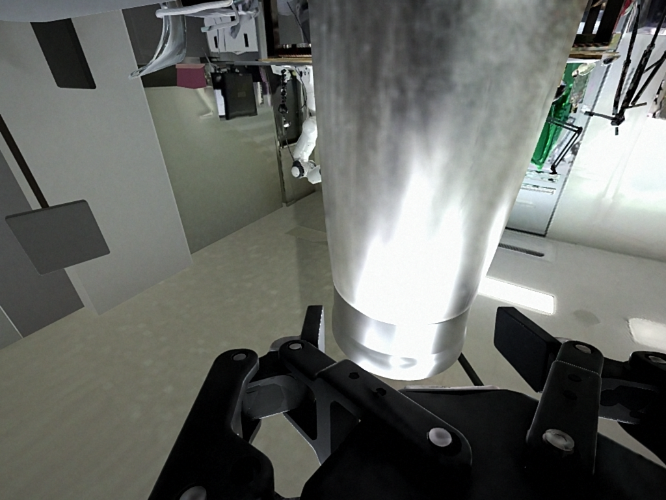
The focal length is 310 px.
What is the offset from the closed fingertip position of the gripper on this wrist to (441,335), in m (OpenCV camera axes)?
(0.014, 0.008, -0.018)

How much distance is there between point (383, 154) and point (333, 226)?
0.146 ft

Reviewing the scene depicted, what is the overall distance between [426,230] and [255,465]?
0.087m

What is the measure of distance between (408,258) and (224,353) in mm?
75

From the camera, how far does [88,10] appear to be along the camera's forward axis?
21.61 inches

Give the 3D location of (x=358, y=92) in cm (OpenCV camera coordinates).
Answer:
(0.8, -5.0, 9.8)

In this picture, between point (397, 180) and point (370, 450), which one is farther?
point (397, 180)

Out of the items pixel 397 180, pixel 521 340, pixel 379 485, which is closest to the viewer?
pixel 379 485

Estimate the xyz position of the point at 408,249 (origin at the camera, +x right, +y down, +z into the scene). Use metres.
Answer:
(0.029, 0.000, 0.119)

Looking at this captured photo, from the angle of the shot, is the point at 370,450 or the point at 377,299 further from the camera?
the point at 377,299

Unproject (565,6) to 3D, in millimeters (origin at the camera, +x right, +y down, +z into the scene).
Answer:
(63, -65, 83)

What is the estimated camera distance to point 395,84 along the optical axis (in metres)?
0.091

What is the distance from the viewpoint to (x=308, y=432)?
101 millimetres

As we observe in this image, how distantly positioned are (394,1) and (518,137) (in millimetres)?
56

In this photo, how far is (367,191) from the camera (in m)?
0.113

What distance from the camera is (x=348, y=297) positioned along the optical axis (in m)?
0.153

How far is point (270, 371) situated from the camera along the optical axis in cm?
10.5

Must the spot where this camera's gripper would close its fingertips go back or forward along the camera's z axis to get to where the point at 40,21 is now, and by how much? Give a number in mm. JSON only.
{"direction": "forward", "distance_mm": 497}

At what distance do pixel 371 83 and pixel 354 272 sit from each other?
0.075m

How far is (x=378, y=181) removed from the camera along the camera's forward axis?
0.109m

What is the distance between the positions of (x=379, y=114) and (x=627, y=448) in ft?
0.347

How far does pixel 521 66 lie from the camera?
0.087 metres

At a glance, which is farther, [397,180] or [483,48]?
[397,180]

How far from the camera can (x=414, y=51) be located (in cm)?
8.6

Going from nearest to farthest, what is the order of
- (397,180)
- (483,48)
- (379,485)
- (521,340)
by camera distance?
(379,485)
(483,48)
(397,180)
(521,340)

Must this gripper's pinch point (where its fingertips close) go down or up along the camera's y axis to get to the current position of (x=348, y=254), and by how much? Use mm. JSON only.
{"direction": "up", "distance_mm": 31}

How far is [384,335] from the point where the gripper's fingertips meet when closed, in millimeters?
23
